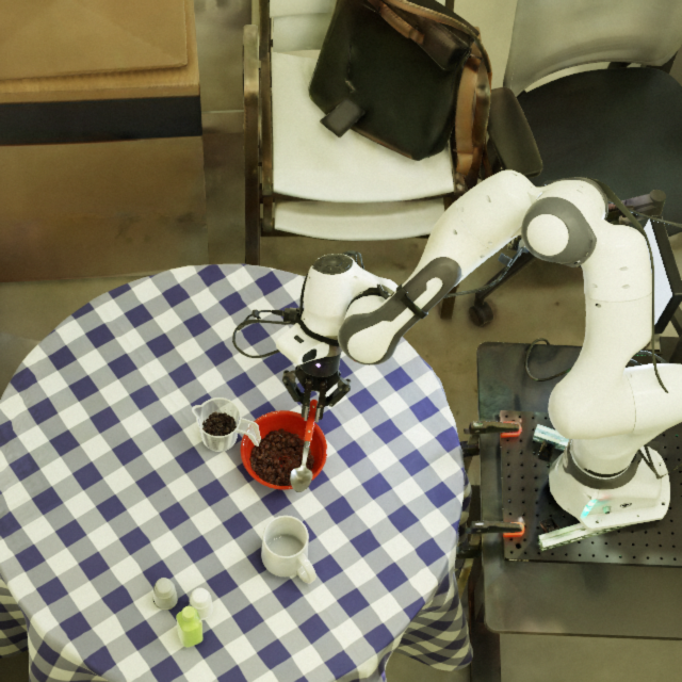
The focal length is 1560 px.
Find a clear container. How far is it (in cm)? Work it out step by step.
Pixel: (213, 440)
Edge pixels: (217, 397), (233, 444)
Span in the image = sqrt((233 - 217)^2 + (444 - 397)^2) = 50 px
True span: about 9.6 cm
Depth = focal length * true span / span in the image = 1560 * 9.6 / 50 = 299.5 cm
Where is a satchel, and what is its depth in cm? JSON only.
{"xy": [396, 88], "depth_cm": 352.0}
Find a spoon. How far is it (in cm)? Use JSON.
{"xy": [299, 478], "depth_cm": 287.0}
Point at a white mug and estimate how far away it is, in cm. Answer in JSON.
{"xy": [276, 541], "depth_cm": 289.5}
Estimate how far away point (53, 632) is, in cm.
279.4
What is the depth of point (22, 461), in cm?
295.3
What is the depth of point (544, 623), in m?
2.821
